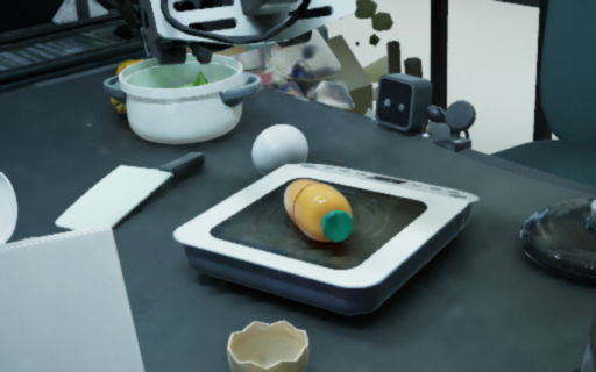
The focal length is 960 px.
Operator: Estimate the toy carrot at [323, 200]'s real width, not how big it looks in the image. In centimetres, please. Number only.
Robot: 3.6
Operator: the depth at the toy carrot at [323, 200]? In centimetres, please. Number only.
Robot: 59.0
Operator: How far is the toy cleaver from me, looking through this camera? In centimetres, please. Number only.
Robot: 78.2
